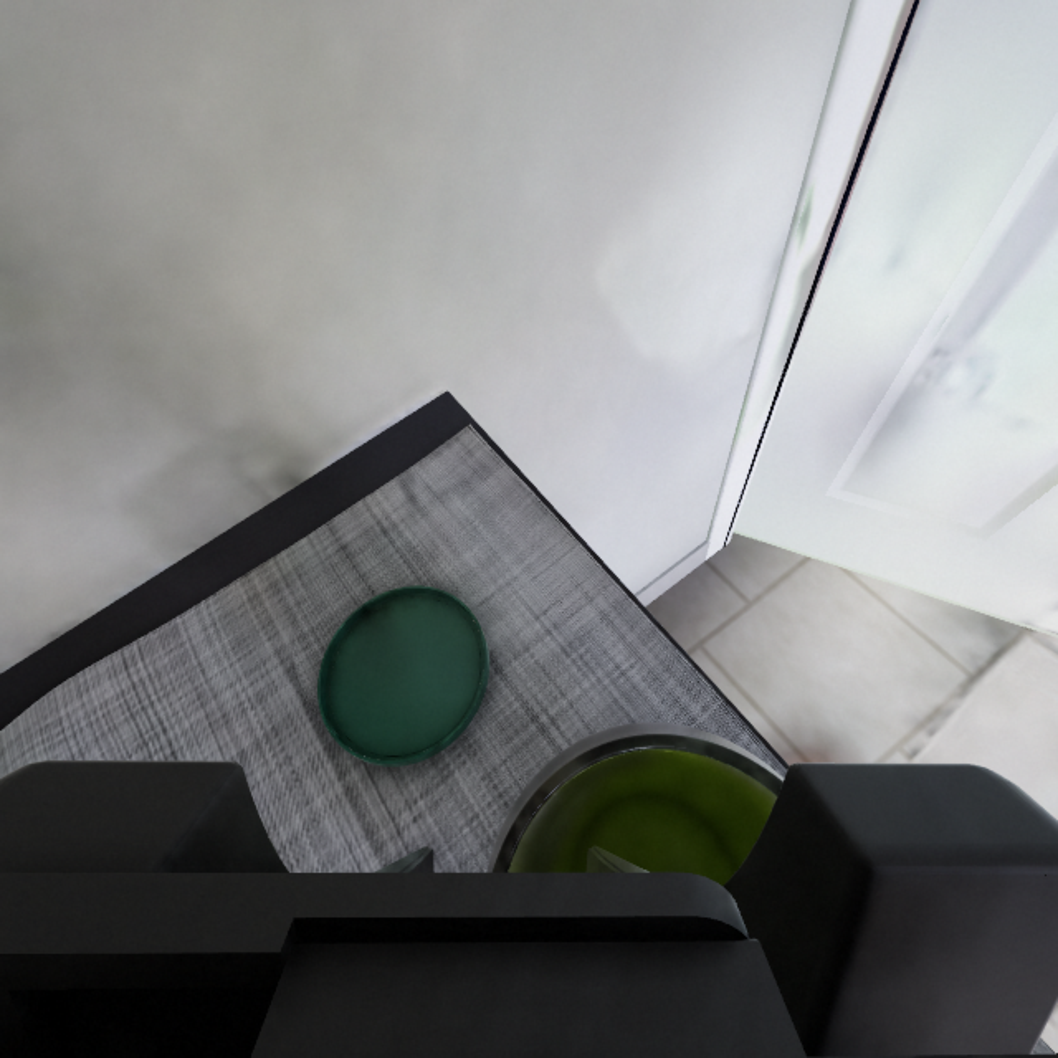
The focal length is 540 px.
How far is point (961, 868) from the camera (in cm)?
4.0
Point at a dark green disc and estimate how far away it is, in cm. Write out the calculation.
Location: (381, 675)
Edges: (337, 742), (470, 610)
Apparent size = sqrt((470 - 337)^2 + (742 - 610)^2) = 187 px
Actual size: about 8.9 cm
Depth = focal length * actual size / apparent size = 540 * 8.9 / 187 = 25.7 cm
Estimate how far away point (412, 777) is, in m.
0.248
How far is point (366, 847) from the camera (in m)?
0.237
